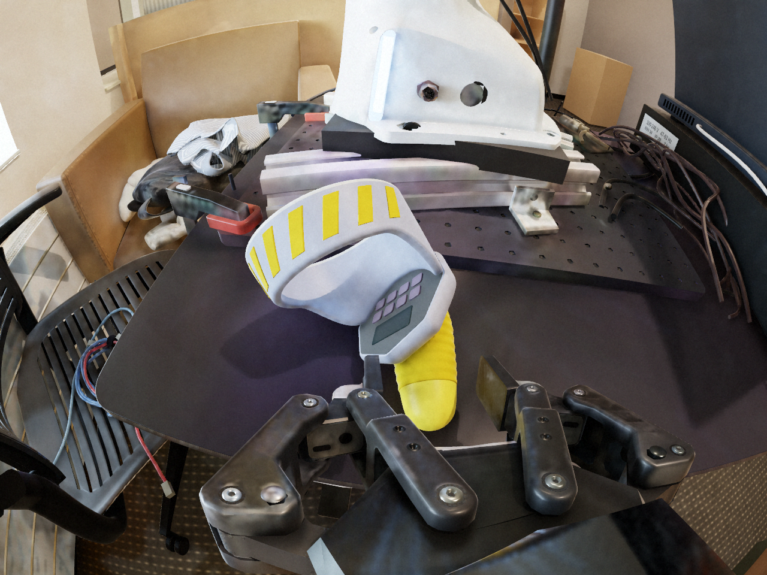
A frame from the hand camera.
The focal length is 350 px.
On which side, left or right, of the fingers is the white ringed gadget? Format: JSON
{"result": "left"}
how much to nudge the hand left or right for point x=506, y=70
Give it in cm. Format: JSON Positive means right.
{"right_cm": 7.8}
Distance from the end of the fingers to point x=228, y=315, please. Give it in cm. Format: JSON
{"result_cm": 14.2}
How far must the jaws travel forward to reach the level of the white ringed gadget in cm? Format: JSON
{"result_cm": 5.4}
Is the fingertip distance to point x=755, y=343 shorter than 60cm? Format: JSON
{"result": true}
Point x=506, y=70 is how far from the camera in cm? Format: JSON
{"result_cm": 22.6}
Which way, up or down in its own camera frame, should the end effector shift to point directly at the white ringed gadget? Format: JSON
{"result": "up"}
